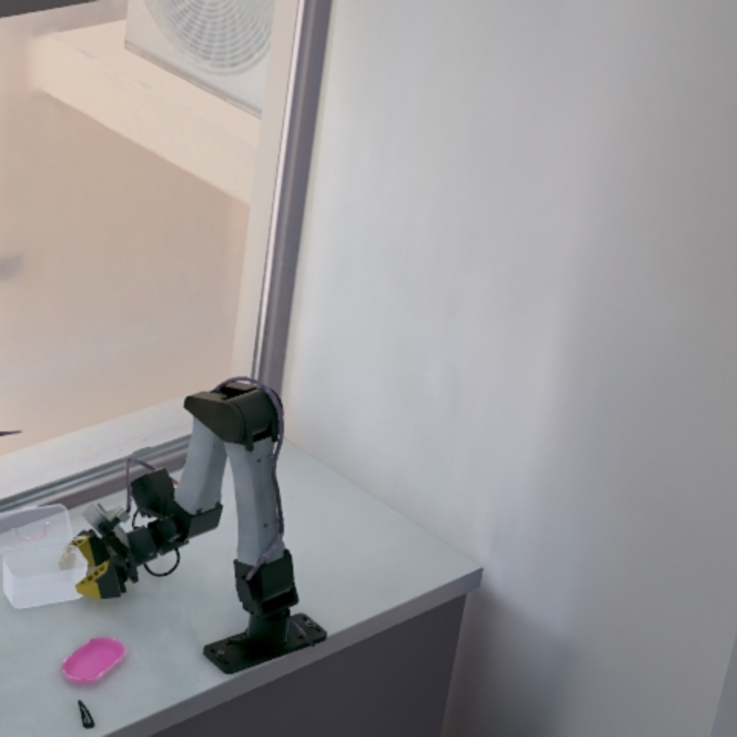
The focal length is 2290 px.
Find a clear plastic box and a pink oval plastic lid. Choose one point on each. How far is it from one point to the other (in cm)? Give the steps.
Clear plastic box: at (23, 538), depth: about 361.0 cm
Pink oval plastic lid: at (92, 654), depth: about 347.9 cm
Gap across the image: about 20.7 cm
Depth gap = 361.0 - 347.9 = 13.1 cm
Distance = sqrt(gap across the image^2 + depth gap^2) = sqrt(20.7^2 + 13.1^2) = 24.5 cm
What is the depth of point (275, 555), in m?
3.49
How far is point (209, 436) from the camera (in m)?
3.49
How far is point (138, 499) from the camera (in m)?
3.65
